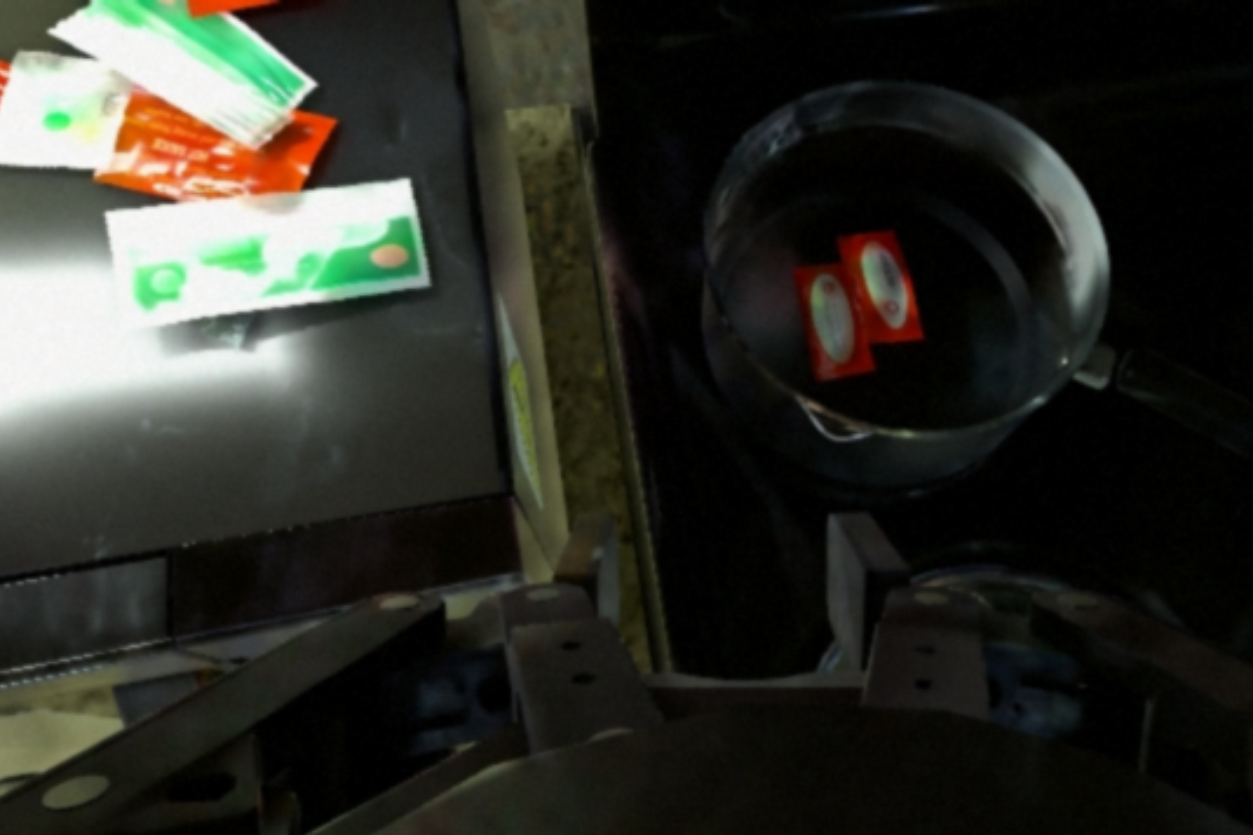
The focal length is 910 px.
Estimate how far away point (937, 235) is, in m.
0.555
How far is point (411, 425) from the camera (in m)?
0.272
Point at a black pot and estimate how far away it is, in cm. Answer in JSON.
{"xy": [820, 181], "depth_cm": 55.5}
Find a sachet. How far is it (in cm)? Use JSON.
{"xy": [834, 357], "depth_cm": 51.9}
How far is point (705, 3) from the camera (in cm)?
49.7
